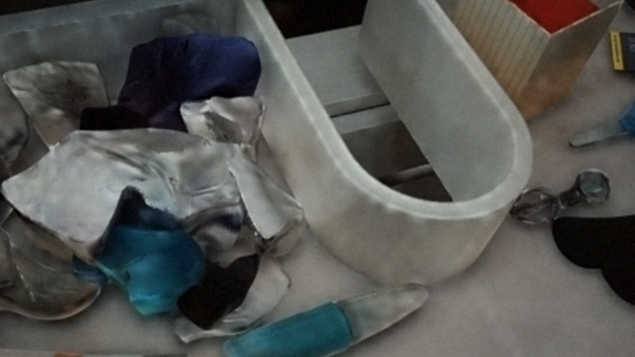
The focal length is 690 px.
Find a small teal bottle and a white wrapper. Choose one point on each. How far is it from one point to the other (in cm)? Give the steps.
Small teal bottle: at (258, 350), depth ≈ 34.2 cm
White wrapper: at (263, 203), depth ≈ 36.0 cm
Offset in the image plane ≈ 7.4 cm
Depth offset = 36.0 - 34.2 = 1.8 cm
Straight-line distance = sqrt(offset in the image plane^2 + depth offset^2) = sqrt(7.4^2 + 1.8^2) = 7.6 cm
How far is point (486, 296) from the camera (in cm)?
40.5
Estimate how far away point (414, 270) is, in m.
0.387
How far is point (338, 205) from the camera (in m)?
0.374
